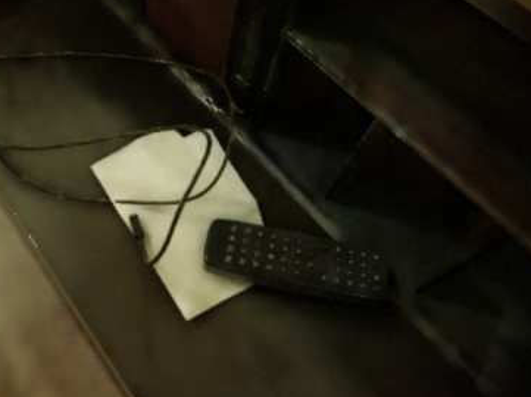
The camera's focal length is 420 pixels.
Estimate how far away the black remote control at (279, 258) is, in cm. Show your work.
Physical size ≈ 16.1 cm
Endpoints: (204, 244), (387, 280)
Apparent size = √((387 - 204)² + (280 - 244)²) = 187 px
Distance from the camera = focal length · physical size / apparent size = 420 · 16.1 / 187 = 36.2 cm
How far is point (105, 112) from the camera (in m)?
0.438
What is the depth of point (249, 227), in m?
0.365
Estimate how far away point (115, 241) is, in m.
0.365
